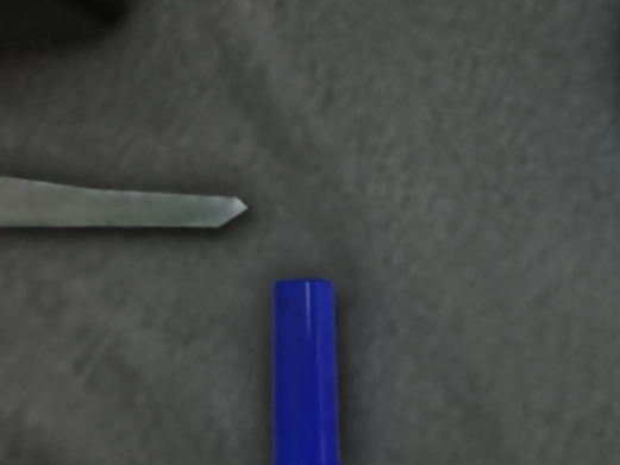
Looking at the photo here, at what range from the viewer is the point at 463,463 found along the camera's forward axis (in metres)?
0.162

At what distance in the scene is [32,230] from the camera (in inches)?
7.48

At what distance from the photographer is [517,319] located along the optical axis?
164 mm

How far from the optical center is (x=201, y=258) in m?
0.181

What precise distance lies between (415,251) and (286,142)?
42 mm

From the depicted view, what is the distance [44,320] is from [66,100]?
2.20 inches

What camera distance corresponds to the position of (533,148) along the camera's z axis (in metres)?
0.168

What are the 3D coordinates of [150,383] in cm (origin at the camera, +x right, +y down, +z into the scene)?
(-3.9, 3.7, 17.9)

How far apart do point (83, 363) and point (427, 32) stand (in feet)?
0.384

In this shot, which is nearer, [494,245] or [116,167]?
[494,245]

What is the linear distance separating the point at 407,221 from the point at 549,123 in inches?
1.60

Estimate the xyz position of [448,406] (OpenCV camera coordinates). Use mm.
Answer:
(32, 40, 164)

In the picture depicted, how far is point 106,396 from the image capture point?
181 millimetres

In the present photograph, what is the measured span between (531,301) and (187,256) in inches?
3.29

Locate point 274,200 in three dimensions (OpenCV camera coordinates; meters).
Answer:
(-0.008, -0.008, 0.179)

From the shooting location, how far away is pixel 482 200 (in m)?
0.169

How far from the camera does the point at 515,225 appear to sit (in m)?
0.167

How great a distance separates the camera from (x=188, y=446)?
0.574 feet

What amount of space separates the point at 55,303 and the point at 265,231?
0.185 ft
